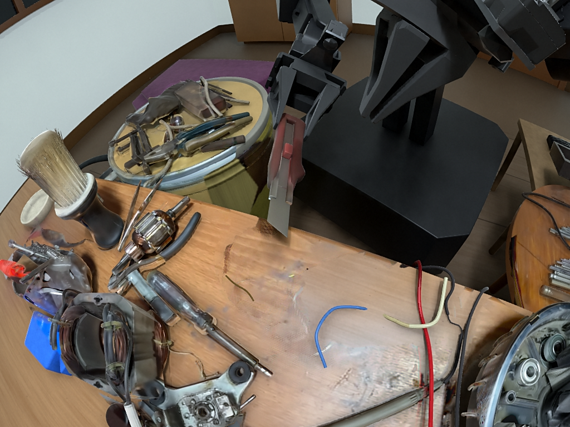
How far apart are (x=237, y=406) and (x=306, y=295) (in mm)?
105

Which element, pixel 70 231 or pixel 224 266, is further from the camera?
pixel 70 231

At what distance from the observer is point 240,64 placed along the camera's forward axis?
5.119 ft

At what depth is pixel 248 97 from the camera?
1.974ft

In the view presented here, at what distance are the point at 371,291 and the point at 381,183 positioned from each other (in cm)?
49.6

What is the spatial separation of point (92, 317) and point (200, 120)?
488 millimetres

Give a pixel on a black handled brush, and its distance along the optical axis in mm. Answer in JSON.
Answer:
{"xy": [69, 180], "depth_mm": 203}

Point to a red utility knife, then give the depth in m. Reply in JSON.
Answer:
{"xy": [281, 198], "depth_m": 0.240}

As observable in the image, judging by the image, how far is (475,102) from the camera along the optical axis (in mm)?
1261

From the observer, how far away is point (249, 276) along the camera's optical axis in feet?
0.786

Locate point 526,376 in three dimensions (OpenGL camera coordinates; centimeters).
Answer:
(14.9, -10.1, -10.5)

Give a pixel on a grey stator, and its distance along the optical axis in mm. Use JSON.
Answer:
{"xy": [137, 348], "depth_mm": 157}

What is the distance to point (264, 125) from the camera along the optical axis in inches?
20.80

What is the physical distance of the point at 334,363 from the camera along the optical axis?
0.609 ft

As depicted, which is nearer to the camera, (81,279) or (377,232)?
(81,279)

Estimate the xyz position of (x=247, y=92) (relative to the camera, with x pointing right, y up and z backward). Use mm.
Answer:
(-89, 289, -618)

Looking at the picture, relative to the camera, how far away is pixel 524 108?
120.5cm

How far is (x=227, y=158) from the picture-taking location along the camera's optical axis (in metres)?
0.478

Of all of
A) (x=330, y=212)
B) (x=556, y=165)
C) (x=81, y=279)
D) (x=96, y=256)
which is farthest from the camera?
(x=330, y=212)

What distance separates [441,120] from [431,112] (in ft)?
0.678
